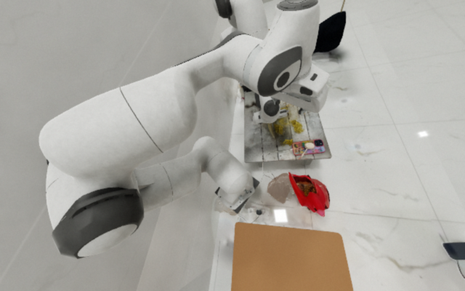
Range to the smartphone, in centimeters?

approx. 79.7 centimetres

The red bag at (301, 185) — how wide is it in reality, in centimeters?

approx. 17.6 centimetres

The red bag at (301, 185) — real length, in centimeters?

approx. 25.3 centimetres

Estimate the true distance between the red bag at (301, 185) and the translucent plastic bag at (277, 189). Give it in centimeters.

approx. 15.3 centimetres

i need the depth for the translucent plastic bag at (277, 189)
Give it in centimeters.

approx. 86.1 centimetres

